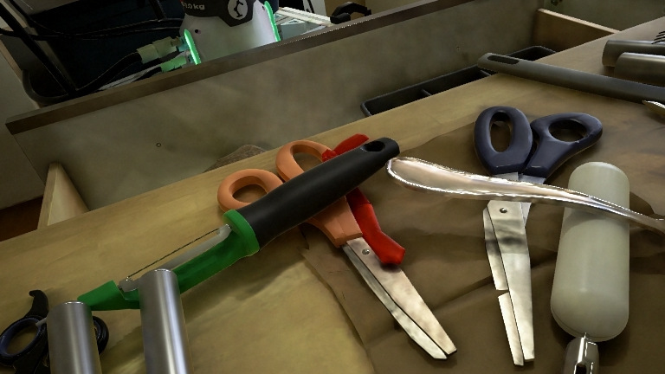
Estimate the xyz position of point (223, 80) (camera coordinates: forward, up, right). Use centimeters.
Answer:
(63.5, 14.5, -14.7)

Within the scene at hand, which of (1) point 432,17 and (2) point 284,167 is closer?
(2) point 284,167

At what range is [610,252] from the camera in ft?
0.67

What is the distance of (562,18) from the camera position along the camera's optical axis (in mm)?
729

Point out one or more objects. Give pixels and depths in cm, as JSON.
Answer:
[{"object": "metal serving spoon", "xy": [439, 178], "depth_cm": 24.5}, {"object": "metal kitchen gadget", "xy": [164, 334], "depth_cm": 18.8}, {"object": "grey kitchen utensil", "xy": [530, 70], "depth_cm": 38.1}, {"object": "blue scissors", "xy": [524, 135], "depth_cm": 30.4}, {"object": "orange scissors", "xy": [412, 319], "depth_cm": 21.0}]

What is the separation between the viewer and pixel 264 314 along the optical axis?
0.23 m

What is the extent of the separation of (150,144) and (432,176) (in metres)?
0.50

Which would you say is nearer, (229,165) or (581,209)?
(581,209)

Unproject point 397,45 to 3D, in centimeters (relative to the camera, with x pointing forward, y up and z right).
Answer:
(71.0, 21.4, 9.9)

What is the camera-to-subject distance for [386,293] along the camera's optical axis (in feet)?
0.74

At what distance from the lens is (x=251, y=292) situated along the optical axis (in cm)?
24.7

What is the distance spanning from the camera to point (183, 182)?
34.2 cm

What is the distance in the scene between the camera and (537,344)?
7.71 inches

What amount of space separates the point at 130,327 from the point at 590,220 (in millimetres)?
233

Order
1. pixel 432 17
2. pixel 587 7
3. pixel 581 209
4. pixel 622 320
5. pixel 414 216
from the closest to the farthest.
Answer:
1. pixel 622 320
2. pixel 581 209
3. pixel 414 216
4. pixel 432 17
5. pixel 587 7

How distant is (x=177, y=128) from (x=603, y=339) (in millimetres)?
577

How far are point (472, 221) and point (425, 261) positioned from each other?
41mm

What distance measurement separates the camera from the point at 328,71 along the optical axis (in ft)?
2.26
